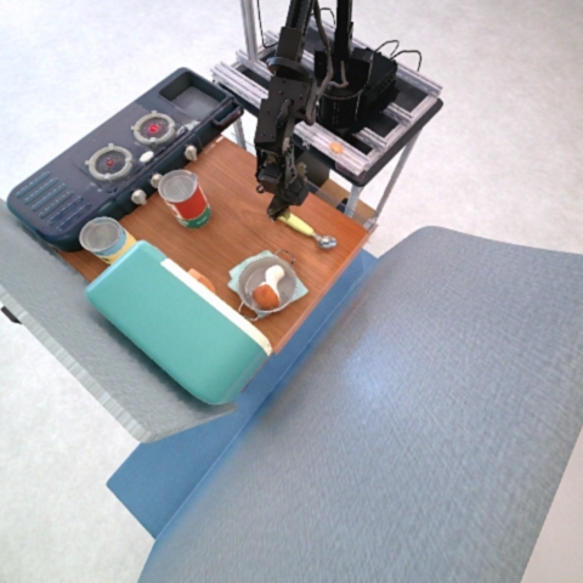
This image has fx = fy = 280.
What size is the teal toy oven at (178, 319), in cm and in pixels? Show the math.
Actual size ≈ 22.3 cm
Endpoints: (115, 261), (247, 381)
Size in the image = √((247 − 115)² + (381 − 261)²) = 178 px
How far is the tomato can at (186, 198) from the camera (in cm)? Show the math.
Actual size ≈ 6.6 cm
Endpoints: (170, 210), (201, 188)
Size in the image = √((201 − 170)² + (210 − 188)²) = 38 px
Depth = focal length × actual size / size in the image = 280 × 6.6 / 38 = 48.6 cm
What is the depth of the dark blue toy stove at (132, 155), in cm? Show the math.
Actual size ≈ 47.0 cm
Endpoints: (31, 230), (223, 89)
Size in the image = √((223 − 31)² + (230 − 89)²) = 238 px
Depth = focal length × actual size / size in the image = 280 × 47.0 / 238 = 55.3 cm
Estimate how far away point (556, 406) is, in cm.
29.2
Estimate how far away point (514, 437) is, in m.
0.29
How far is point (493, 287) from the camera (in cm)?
40.8
